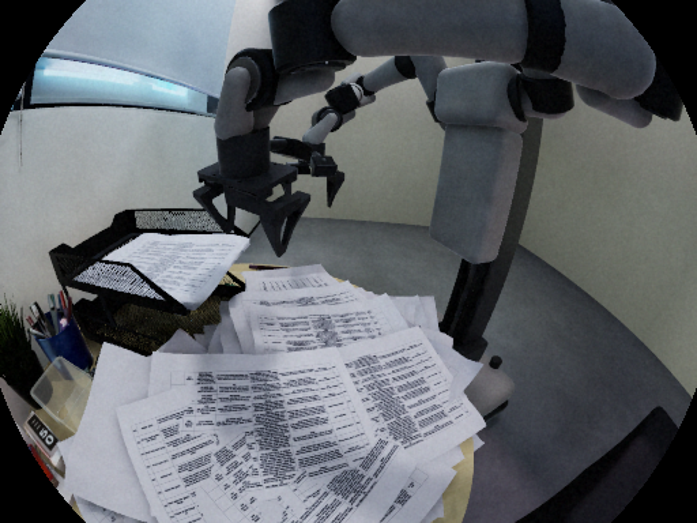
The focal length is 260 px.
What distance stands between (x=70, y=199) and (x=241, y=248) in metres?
0.49

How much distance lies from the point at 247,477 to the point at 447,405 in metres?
0.28

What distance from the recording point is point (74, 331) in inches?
9.07

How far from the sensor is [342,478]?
0.693 ft

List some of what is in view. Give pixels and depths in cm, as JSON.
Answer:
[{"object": "white printed sheet", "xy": [380, 365], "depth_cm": 36.6}]

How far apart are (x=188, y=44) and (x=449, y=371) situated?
135.1 cm

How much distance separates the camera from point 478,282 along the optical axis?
587 mm

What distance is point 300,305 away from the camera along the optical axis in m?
0.49

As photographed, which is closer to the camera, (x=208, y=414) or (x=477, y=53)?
(x=477, y=53)

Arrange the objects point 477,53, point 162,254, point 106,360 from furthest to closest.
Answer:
point 162,254, point 106,360, point 477,53

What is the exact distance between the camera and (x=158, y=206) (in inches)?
29.11

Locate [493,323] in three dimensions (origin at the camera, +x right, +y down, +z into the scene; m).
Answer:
(0.808, 0.345, 1.237)

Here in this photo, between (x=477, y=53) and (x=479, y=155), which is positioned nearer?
(x=477, y=53)

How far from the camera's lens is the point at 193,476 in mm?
170

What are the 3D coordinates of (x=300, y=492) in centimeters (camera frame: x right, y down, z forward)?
(-5.1, 24.5, 19.0)

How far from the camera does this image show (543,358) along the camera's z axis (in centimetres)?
96.4

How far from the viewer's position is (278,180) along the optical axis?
0.767 feet

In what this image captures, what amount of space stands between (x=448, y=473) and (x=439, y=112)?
2.063 feet
